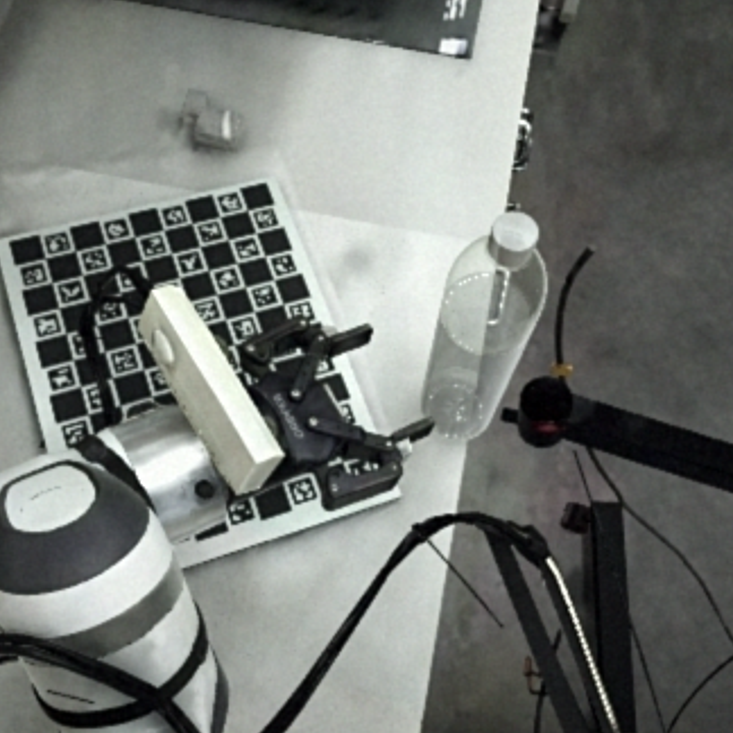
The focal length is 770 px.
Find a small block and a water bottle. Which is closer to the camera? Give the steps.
Small block: at (216, 127), depth ≈ 82.9 cm
Water bottle: at (473, 347), depth ≈ 55.8 cm
Depths: 55.8 < 82.9
Closer to the camera: water bottle
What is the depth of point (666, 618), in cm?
156.5
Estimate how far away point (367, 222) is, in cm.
82.5
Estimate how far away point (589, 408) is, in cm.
45.0
